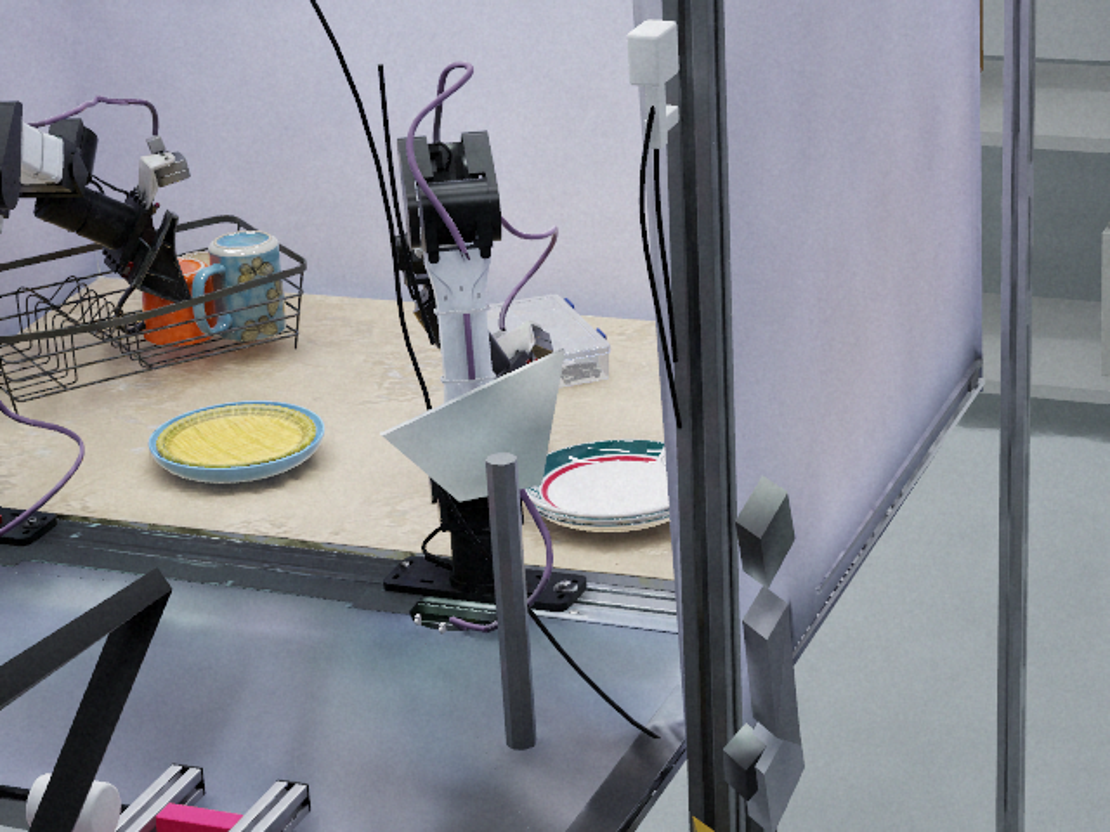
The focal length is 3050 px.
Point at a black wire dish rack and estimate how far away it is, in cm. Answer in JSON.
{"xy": [101, 323], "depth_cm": 353.4}
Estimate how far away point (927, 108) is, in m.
3.317
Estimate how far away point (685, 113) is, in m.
2.473
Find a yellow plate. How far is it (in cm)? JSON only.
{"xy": [212, 437], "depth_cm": 343.1}
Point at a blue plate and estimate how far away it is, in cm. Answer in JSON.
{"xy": [276, 467], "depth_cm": 332.0}
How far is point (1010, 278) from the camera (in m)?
3.557
